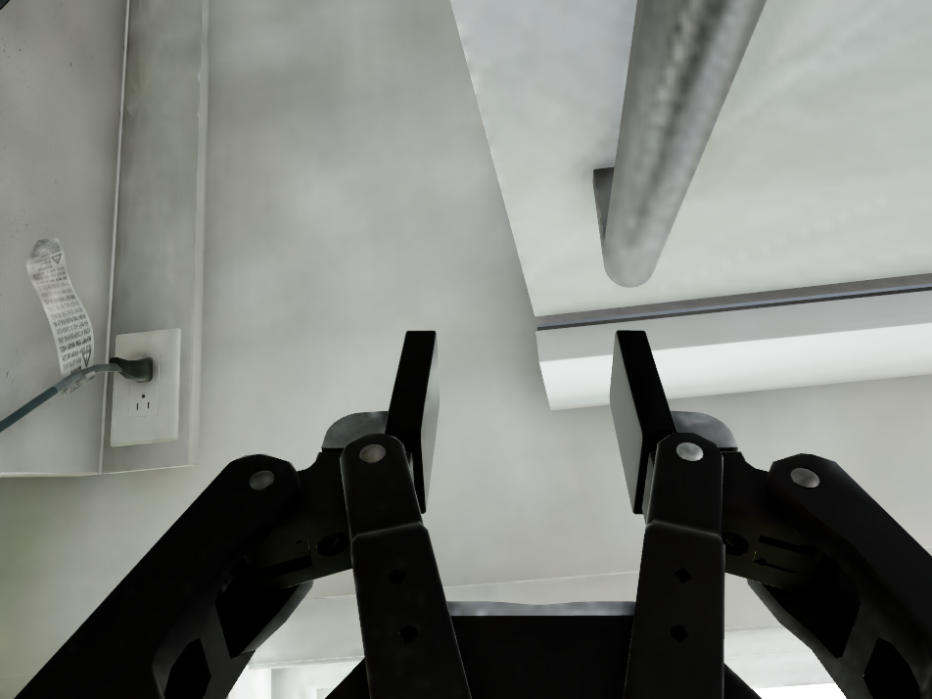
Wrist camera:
- how much do we shift the wrist sideways to center the fingers on the spot at pixel column 904, row 2
I need it in cm.
- right 8 centimeters
- How far to the left or right of where the gripper is pointing is the spot at pixel column 876, row 54, in cm?
- right 8 centimeters
- How far the fingers are from the spot at pixel column 808, row 189, in cm?
- approximately 14 centimeters
- depth from camera for the spot at pixel column 876, row 54
I need it in cm.
- approximately 17 centimeters
